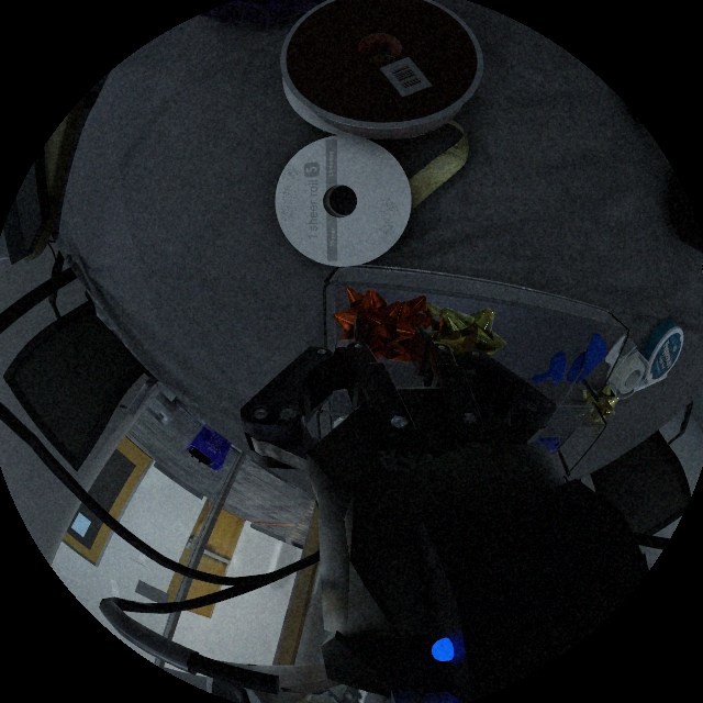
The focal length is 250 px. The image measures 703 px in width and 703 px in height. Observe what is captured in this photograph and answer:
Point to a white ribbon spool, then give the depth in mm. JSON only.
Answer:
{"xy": [374, 191], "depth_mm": 124}

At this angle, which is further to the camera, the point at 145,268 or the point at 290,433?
the point at 145,268

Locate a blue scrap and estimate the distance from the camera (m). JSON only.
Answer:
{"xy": [557, 368], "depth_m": 0.171}

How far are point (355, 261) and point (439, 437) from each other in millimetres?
113

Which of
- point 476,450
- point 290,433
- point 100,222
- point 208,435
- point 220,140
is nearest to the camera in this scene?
point 476,450

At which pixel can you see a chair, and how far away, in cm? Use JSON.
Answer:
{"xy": [67, 405], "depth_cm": 45.6}

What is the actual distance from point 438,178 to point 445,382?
4.82 inches

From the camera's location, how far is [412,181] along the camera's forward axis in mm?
132

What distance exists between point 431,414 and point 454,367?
2.8 cm

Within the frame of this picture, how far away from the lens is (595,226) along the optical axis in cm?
11.4

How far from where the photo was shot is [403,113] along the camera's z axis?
7.7 cm

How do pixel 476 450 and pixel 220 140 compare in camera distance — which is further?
pixel 220 140

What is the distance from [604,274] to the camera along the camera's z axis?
0.428ft

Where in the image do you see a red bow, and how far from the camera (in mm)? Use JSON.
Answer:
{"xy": [387, 341], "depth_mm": 166}

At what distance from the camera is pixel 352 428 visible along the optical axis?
0.084 metres

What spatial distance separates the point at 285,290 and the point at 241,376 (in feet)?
0.402

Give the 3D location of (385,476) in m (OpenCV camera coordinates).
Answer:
(0.010, 0.036, 0.067)

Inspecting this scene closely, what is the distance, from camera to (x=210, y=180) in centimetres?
14.3

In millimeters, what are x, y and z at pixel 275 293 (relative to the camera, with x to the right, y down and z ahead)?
(-60, -45, 191)

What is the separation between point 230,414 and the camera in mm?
305

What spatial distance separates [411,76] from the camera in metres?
0.064
